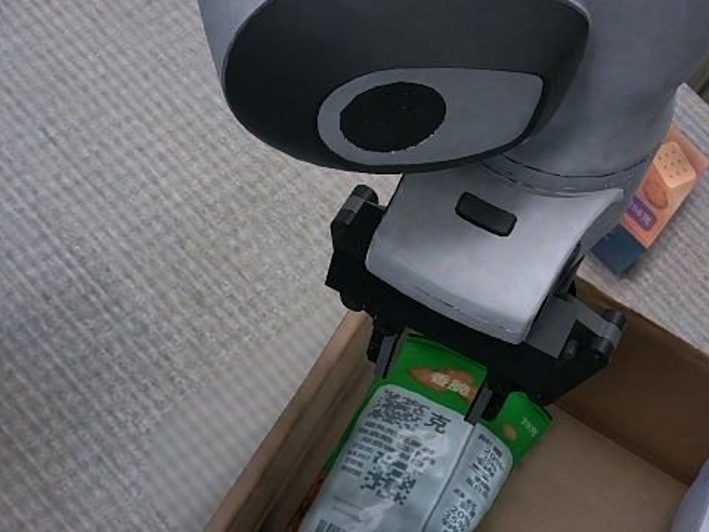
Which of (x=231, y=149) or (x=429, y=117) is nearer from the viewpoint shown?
(x=429, y=117)

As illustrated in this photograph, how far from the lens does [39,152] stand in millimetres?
860

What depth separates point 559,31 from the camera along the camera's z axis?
1.373ft

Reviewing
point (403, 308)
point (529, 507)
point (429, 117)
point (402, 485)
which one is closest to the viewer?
point (429, 117)

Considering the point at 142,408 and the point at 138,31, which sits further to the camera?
the point at 138,31

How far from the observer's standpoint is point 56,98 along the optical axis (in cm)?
88.4

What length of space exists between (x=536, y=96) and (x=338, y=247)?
113mm

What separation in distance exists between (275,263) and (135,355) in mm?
108

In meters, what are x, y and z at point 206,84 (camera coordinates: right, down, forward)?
(-0.096, -0.117, 0.919)

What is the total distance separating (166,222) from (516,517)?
273 mm

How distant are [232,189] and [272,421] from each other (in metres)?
0.16

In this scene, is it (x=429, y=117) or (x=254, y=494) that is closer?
(x=429, y=117)

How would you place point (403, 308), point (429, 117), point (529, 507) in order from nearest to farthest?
1. point (429, 117)
2. point (403, 308)
3. point (529, 507)

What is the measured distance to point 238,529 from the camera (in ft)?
2.28

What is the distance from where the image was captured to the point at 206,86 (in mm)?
918

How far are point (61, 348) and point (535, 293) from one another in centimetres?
38.7

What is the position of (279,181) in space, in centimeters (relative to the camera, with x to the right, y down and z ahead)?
(-4.7, -5.4, 89.5)

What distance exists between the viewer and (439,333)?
0.52m

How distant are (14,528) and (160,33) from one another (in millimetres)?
351

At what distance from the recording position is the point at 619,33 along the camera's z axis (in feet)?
1.43

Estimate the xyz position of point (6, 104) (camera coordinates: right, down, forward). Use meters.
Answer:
(-0.213, -0.099, 0.872)

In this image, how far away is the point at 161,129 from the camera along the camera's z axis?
2.927ft

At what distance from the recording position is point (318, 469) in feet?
2.61
